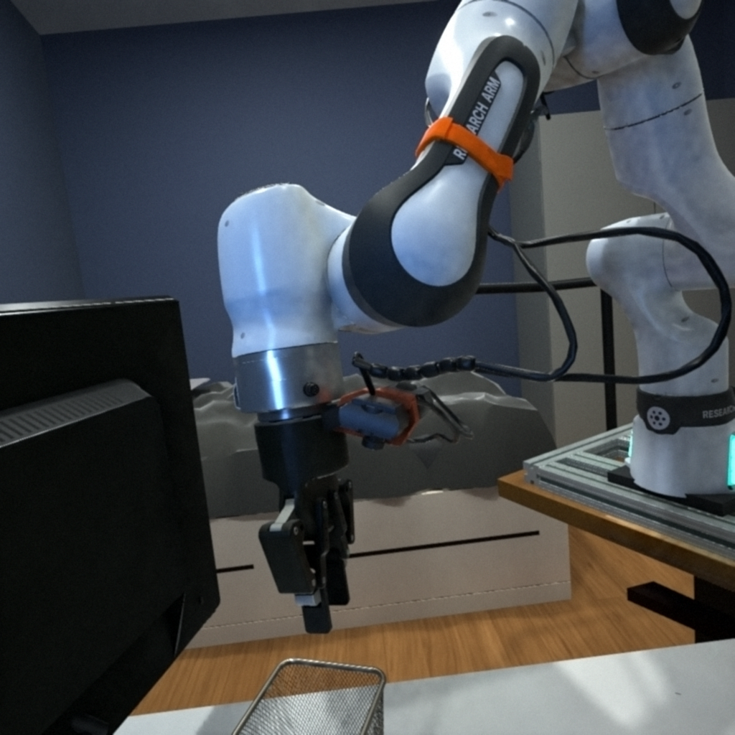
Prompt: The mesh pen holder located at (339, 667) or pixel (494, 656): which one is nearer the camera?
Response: mesh pen holder located at (339, 667)

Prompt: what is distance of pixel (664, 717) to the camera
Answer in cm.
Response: 49.3

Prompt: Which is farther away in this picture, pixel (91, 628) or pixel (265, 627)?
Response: pixel (265, 627)

